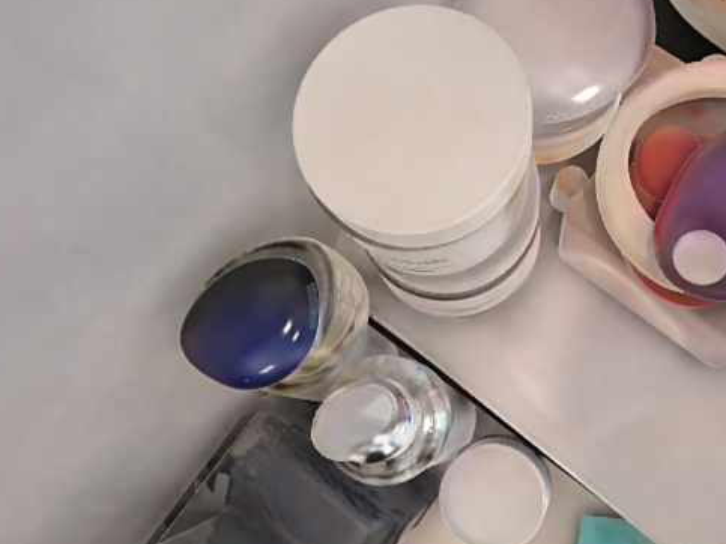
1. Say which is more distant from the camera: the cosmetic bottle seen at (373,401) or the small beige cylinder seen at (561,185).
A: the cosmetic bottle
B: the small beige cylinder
B
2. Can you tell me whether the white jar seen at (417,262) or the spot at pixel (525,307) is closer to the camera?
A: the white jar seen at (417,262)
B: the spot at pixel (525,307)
A
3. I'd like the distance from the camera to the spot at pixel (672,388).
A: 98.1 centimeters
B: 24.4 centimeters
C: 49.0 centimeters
B
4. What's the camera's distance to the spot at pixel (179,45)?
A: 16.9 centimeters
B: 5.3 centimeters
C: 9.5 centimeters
A
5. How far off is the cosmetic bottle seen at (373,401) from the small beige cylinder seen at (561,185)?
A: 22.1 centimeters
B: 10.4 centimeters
B
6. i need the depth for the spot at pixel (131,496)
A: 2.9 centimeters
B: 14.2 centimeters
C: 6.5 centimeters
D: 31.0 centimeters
D
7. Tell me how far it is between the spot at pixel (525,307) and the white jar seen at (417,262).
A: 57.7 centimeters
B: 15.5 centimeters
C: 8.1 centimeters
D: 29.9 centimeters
C
